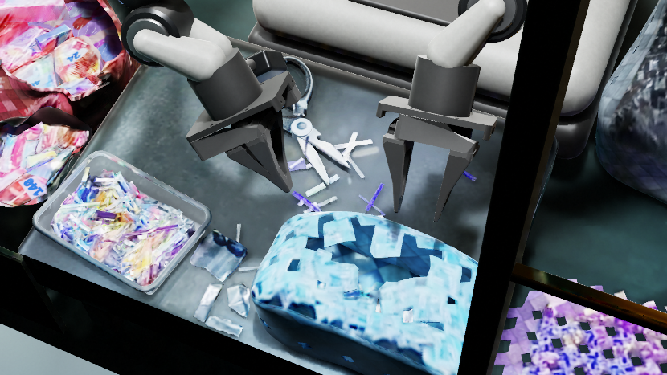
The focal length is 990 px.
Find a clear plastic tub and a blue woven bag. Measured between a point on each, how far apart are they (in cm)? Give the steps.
Clear plastic tub: pixel (157, 187), depth ≈ 113.2 cm
Blue woven bag: pixel (382, 263), depth ≈ 108.2 cm
Gap in the image plane ≈ 26.3 cm
Depth gap = 113.2 − 108.2 = 5.0 cm
Straight-line distance = √(gap in the image plane² + depth gap²) = √(26.3² + 5.0²) = 26.8 cm
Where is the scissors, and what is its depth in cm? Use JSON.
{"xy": [308, 135], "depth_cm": 117.4}
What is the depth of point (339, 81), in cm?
122.8
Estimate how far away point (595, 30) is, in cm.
124.7
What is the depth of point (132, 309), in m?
1.12
